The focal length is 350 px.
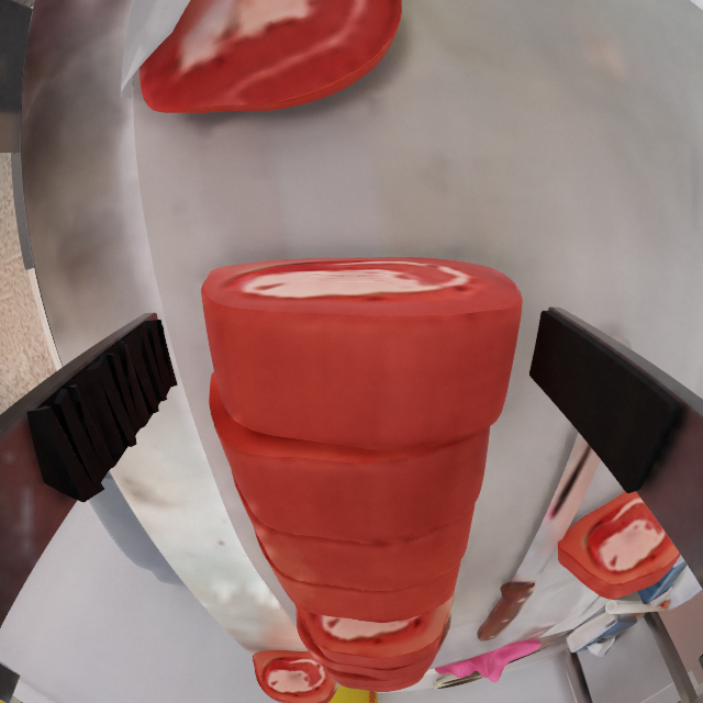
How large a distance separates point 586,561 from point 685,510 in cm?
19.6

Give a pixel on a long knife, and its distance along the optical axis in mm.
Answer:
(568, 489), 162 mm

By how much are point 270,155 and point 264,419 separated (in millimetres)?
91

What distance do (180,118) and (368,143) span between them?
7.1cm

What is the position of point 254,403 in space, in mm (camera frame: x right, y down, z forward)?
(-20, 11, 71)

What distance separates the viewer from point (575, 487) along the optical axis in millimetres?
161

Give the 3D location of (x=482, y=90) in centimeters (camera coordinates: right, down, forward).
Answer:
(4.8, -9.6, 9.6)

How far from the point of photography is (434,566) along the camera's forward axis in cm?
9.2

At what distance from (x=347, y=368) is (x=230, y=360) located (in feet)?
0.084

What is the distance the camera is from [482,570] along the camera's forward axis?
0.693 ft

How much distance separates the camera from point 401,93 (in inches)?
3.86

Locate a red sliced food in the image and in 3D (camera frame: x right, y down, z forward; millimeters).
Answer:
(385, 331), at (6, -3, 58)

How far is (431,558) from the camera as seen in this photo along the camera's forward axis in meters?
0.090

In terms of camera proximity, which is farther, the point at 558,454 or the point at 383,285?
the point at 558,454

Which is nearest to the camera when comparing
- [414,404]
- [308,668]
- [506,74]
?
[414,404]

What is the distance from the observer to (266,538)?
95mm

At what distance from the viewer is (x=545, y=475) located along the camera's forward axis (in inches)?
6.72

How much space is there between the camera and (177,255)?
0.390 ft

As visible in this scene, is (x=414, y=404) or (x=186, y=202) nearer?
(x=414, y=404)
